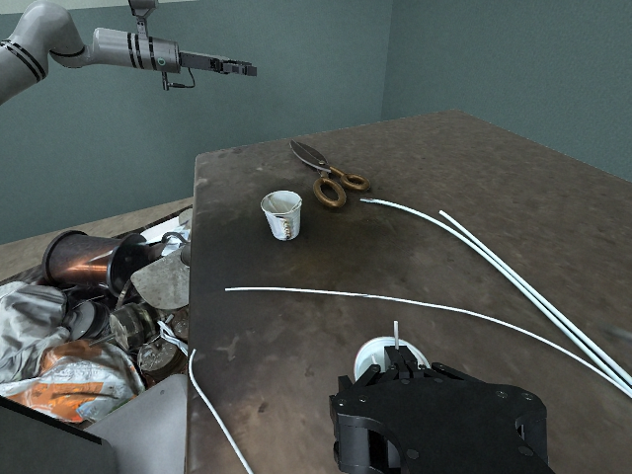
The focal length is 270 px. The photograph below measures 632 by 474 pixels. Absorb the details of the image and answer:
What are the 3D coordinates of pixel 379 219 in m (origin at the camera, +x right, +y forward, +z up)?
(0.091, 0.386, 0.025)

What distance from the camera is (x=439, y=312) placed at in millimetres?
272

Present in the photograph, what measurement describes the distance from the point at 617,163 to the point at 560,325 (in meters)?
0.926

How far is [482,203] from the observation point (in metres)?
0.401

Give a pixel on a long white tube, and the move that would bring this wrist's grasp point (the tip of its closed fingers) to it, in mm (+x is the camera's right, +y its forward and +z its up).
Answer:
[579, 343], offset (178, 55, -12)

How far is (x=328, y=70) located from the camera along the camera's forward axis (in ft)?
5.599

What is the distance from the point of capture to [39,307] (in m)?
0.911

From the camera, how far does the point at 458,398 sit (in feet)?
0.383

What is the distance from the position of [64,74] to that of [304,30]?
1.257 metres

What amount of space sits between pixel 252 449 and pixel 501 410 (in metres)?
0.173

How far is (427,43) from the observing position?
1.409m

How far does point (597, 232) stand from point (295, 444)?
430mm

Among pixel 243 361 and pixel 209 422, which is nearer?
pixel 209 422

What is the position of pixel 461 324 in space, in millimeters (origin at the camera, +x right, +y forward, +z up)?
(141, 261, -84)

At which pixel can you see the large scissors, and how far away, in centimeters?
(313, 153), 54.0 centimeters

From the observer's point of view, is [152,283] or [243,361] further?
[152,283]

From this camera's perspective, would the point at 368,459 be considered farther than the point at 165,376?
No

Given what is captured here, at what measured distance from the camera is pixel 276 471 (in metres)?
0.188

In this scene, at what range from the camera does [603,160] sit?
838 mm

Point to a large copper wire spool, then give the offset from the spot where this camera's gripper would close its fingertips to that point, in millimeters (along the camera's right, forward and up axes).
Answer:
(59,259), offset (-1030, 848, -4)
